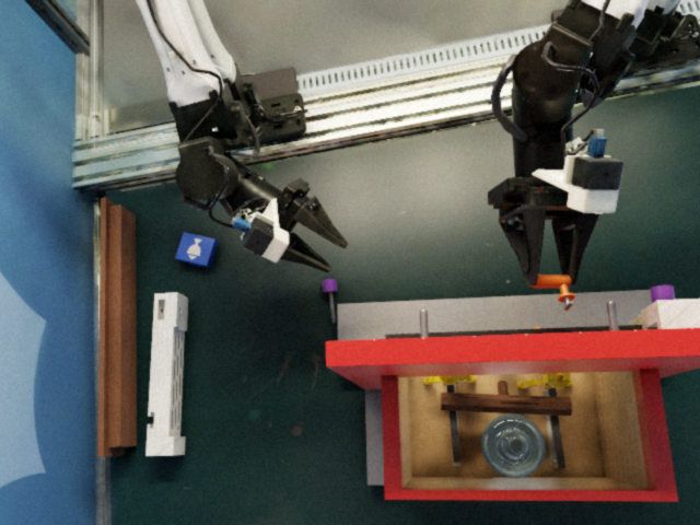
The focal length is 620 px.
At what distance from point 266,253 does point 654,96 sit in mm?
654

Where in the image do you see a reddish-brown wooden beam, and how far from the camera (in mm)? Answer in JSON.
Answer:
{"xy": [119, 358], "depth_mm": 912}

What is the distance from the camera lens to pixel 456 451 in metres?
0.79

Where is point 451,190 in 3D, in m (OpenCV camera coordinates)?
(0.156, -0.110, 0.959)

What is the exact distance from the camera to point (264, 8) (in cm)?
110.1

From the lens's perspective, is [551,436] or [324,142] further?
[324,142]

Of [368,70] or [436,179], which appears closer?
[436,179]

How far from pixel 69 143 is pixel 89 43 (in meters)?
0.21

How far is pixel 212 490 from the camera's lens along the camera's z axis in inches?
35.04

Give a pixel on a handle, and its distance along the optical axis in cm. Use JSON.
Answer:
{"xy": [562, 281], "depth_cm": 61.7}

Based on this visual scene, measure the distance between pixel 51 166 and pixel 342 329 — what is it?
0.56 m

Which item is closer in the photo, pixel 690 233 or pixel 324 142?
pixel 690 233

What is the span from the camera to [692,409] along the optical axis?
82.9 centimetres

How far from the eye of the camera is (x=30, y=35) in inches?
39.36

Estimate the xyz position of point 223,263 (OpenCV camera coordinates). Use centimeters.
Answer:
(-20.2, 0.1, 98.3)

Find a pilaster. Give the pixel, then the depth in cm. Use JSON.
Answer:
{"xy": [168, 436], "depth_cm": 87.9}

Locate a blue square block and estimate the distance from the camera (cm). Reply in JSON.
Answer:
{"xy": [194, 253], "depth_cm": 97.1}

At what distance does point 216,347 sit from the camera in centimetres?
94.7

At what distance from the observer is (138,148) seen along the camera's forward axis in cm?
106.5

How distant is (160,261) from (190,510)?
15.10 inches

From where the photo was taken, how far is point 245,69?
3.519 feet
